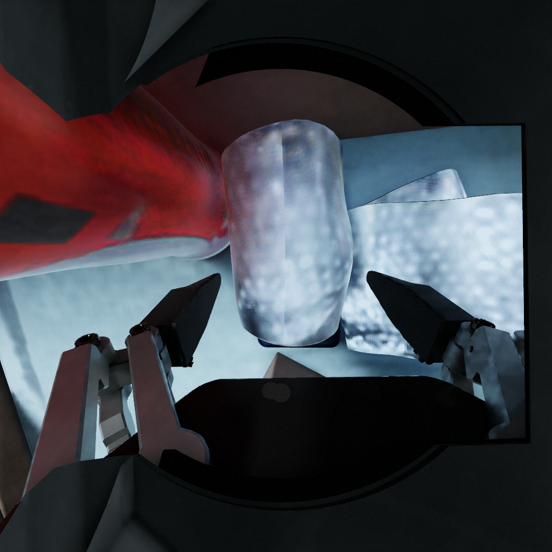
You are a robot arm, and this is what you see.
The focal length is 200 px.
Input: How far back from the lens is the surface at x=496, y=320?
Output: 0.133 m
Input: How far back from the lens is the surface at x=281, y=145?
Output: 0.088 m
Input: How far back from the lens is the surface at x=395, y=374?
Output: 0.194 m
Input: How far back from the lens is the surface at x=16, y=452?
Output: 0.285 m
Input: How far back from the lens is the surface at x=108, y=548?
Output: 0.010 m
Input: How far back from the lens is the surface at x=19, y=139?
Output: 0.038 m
